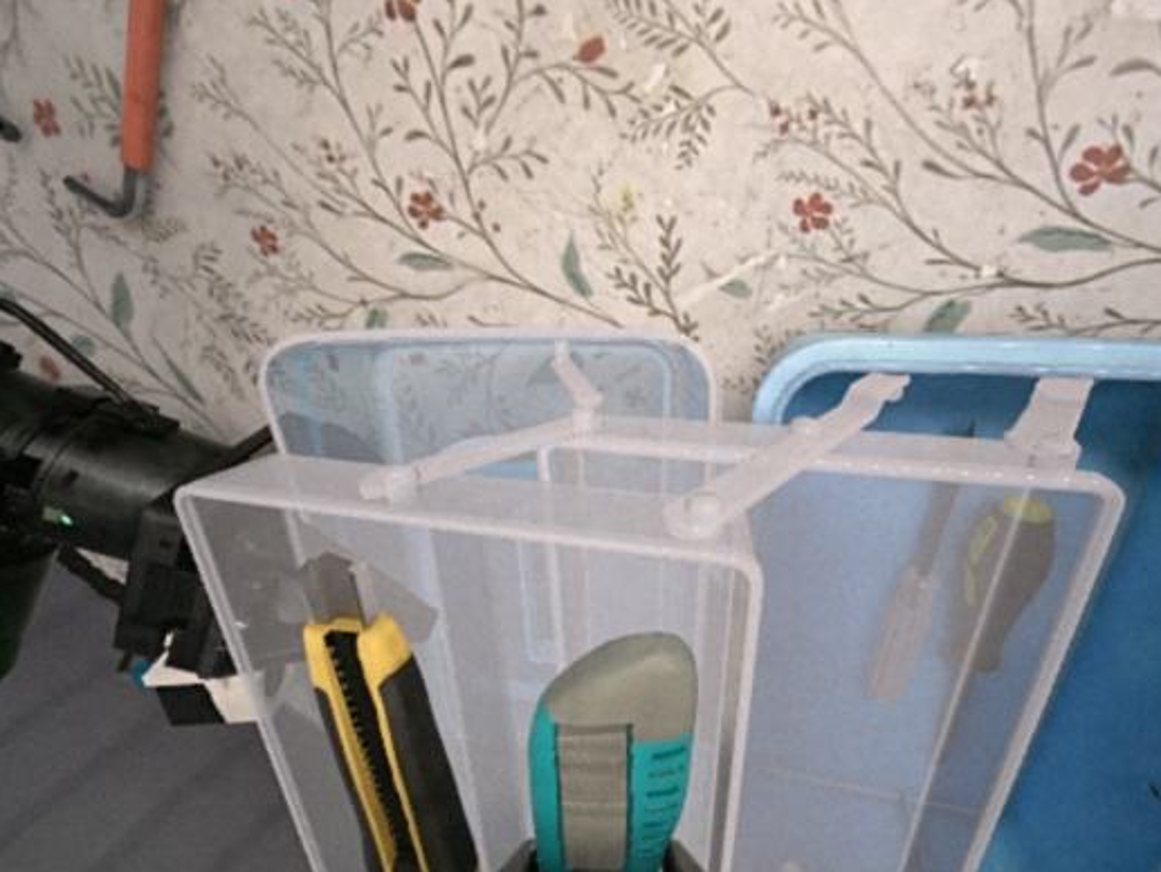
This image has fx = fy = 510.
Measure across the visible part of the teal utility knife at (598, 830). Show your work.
Real size ≈ 3.1 cm
Edge pixels: (532, 823), (671, 839)
Size in the image = √((671 − 532)² + (839 − 823)²) = 140 px
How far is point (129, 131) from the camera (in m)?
0.234
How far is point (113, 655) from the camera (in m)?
0.396
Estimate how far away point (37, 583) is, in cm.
20.9
